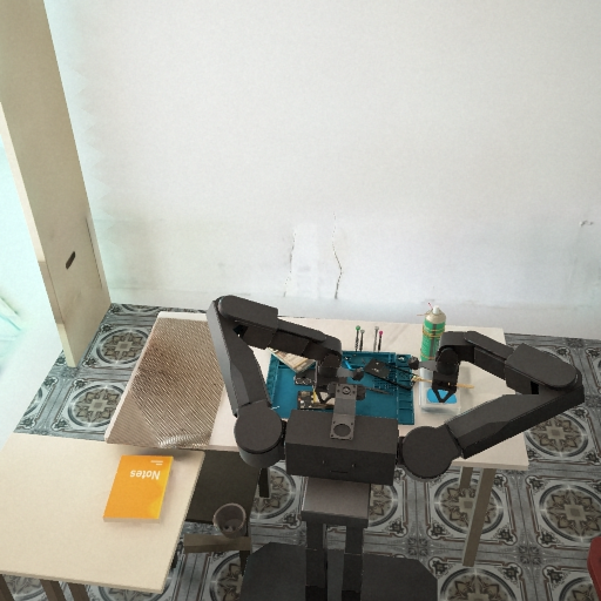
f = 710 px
What is the distance between the spot at (196,336) and the brown woven placemat located at (153,405), measured point to point? Round it.
Answer: 1 ft
How far is the brown woven placemat located at (153,405) from me, looking through this camera? Round it.
Answer: 7 ft
depth of the spot at (196,336) relative to the spot at (348,532), how much more
Round it.
Answer: 2 ft
Where along the depth axis is the spot at (238,362), counting from the camera? Round it.
Answer: 6 ft
Estimate how far the spot at (238,362) lies from the translucent plastic box located at (453,409) in the physical scene. Round it.
Answer: 2 ft
